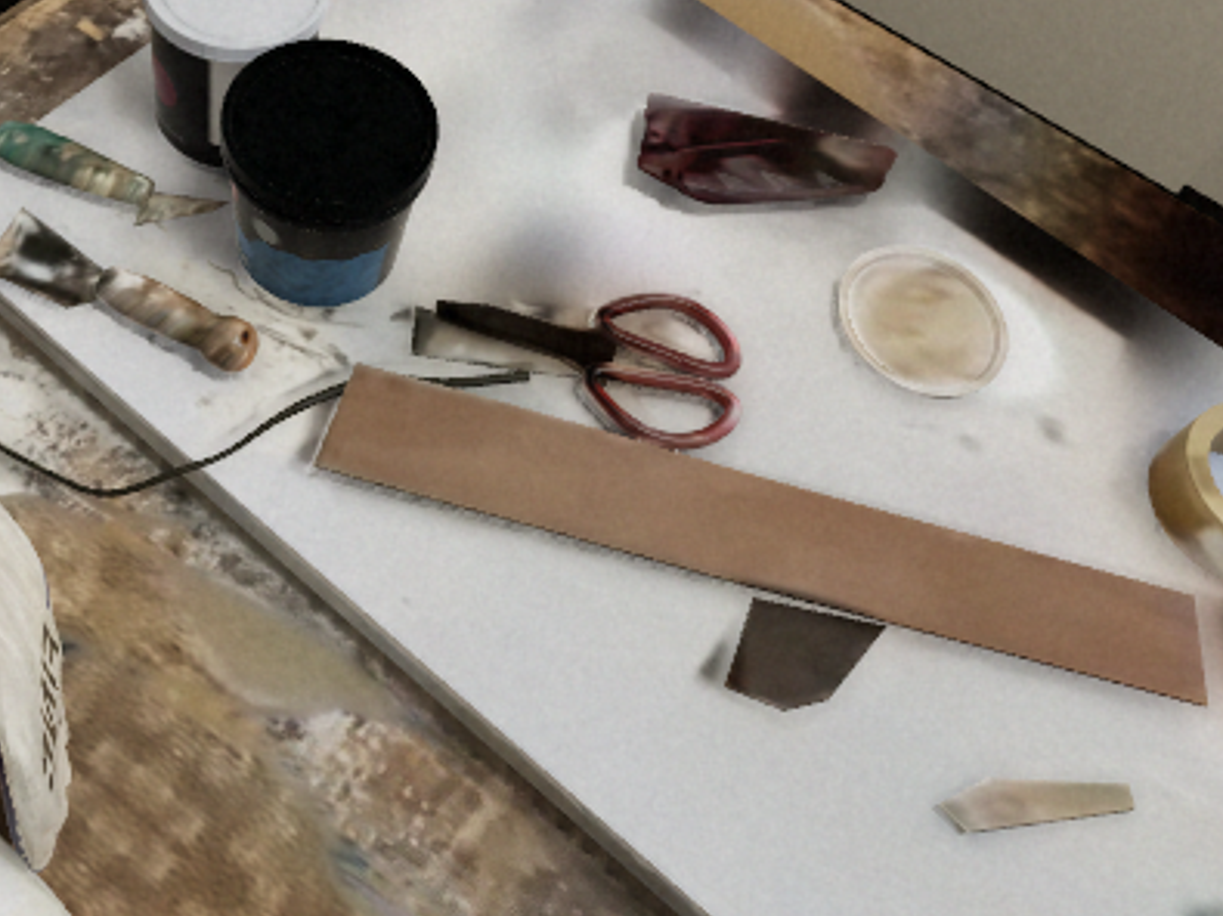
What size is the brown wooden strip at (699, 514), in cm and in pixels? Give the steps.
Physical size ≈ 52.5 cm
Opposite edges: (334, 414), (1201, 653)
Size in the image = √((1201 - 334)² + (653 - 414)²) = 899 px
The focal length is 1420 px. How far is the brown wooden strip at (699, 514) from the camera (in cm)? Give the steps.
Depth = focal length × physical size / size in the image = 1420 × 52.5 / 899 = 82.9 cm
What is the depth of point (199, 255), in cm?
89.0
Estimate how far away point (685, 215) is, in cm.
96.3
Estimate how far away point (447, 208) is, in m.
0.94
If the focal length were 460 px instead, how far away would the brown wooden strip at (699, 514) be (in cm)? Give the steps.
Depth = focal length × physical size / size in the image = 460 × 52.5 / 899 = 26.9 cm
